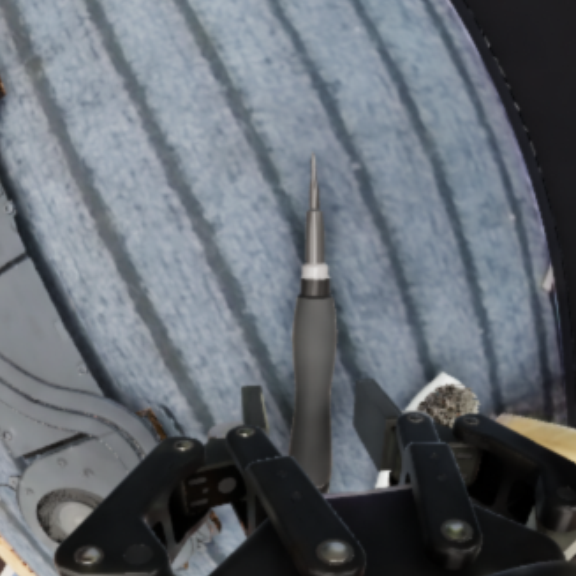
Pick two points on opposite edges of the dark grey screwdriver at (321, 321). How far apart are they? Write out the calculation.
Physical span ≈ 1.7 cm
Endpoints: (294, 321), (336, 322)
Apparent span = √((336 − 294)² + (322 − 321)²) = 42 px
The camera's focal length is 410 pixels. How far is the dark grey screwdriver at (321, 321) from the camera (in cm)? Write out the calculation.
Depth = focal length × physical span ÷ apparent span = 410 × 1.7 ÷ 42 = 16.6 cm
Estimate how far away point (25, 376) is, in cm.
16.9
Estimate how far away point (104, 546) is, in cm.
7.5
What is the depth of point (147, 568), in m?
0.070
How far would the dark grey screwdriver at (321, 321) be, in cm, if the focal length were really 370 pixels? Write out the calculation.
Depth = focal length × physical span ÷ apparent span = 370 × 1.7 ÷ 42 = 15.0 cm
